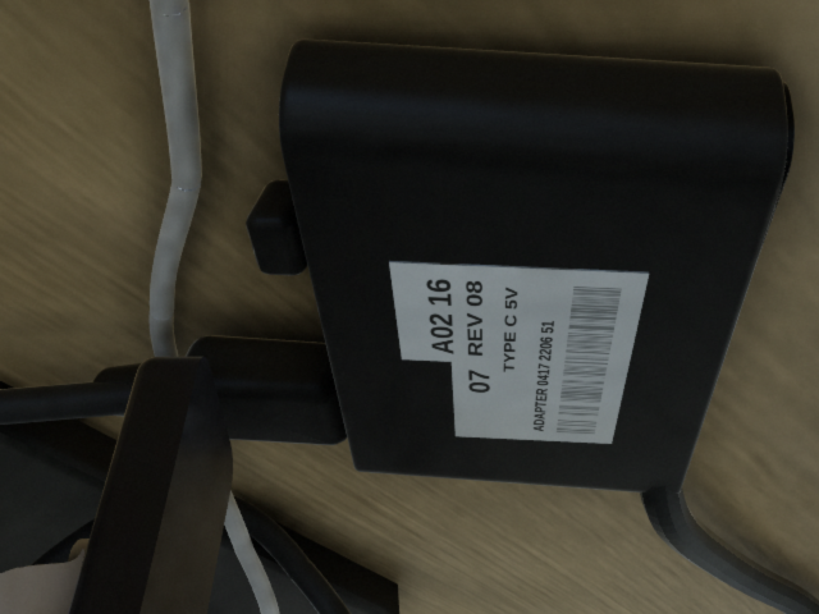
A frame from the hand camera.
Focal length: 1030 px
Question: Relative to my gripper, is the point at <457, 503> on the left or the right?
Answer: left

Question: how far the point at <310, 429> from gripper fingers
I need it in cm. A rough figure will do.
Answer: 5cm

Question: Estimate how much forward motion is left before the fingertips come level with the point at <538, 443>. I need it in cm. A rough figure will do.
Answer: 1cm

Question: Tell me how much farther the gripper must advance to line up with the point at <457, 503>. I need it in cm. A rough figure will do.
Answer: 4cm

